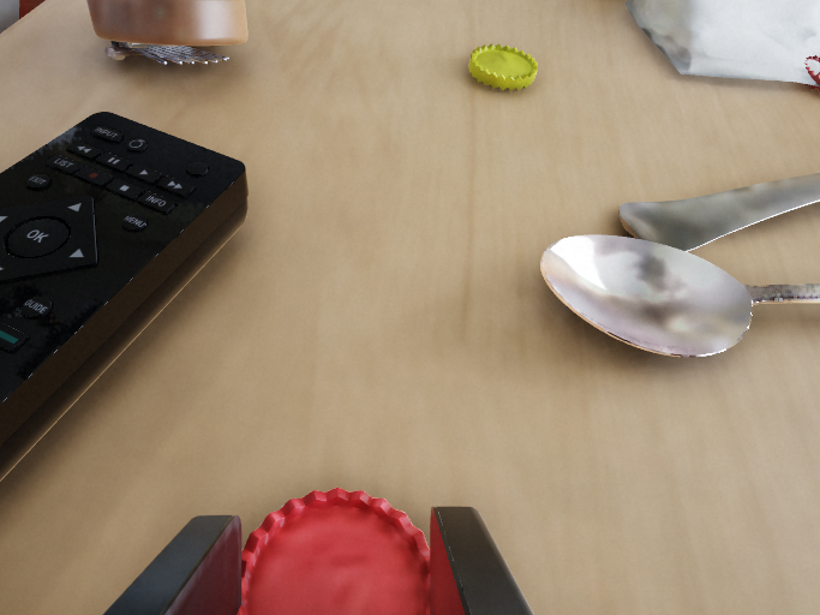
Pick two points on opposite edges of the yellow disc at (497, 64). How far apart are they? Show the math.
True size: about 3.1 cm
Edges: (470, 58), (535, 74)
Apparent size = sqrt((535 - 470)^2 + (74 - 58)^2) = 67 px
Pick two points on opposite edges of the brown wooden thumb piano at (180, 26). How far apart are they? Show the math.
True size: about 6.2 cm
Edges: (92, 24), (247, 29)
Apparent size = sqrt((247 - 92)^2 + (29 - 24)^2) = 155 px
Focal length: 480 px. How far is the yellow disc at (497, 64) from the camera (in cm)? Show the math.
Depth = focal length * true size / apparent size = 480 * 3.1 / 67 = 22.2 cm
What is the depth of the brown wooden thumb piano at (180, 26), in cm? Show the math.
Depth = focal length * true size / apparent size = 480 * 6.2 / 155 = 19.2 cm
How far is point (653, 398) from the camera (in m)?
0.135
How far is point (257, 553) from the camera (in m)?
0.076
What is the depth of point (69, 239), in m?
0.116
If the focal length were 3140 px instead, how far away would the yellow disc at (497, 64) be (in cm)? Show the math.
Depth = focal length * true size / apparent size = 3140 * 3.1 / 67 = 145.3 cm
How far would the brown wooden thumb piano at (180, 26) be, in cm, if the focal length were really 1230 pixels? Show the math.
Depth = focal length * true size / apparent size = 1230 * 6.2 / 155 = 49.2 cm
